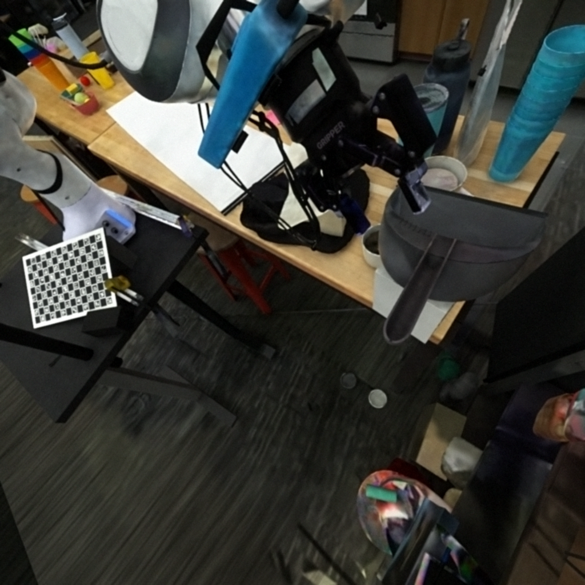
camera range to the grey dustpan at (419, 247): 33 centimetres.
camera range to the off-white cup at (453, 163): 53 centimetres.
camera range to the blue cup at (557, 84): 43 centimetres.
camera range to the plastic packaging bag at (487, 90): 49 centimetres.
